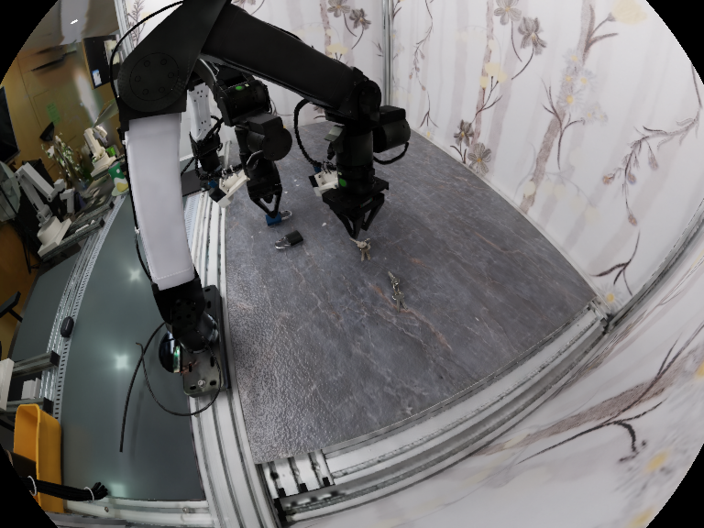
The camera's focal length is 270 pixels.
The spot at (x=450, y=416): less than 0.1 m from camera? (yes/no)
no
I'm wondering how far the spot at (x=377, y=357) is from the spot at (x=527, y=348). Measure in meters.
0.252 m
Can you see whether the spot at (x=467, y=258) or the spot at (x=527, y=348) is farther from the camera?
the spot at (x=467, y=258)
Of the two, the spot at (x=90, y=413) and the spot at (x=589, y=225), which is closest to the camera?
the spot at (x=90, y=413)
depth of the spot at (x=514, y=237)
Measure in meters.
0.540 m
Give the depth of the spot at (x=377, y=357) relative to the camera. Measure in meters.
0.386 m
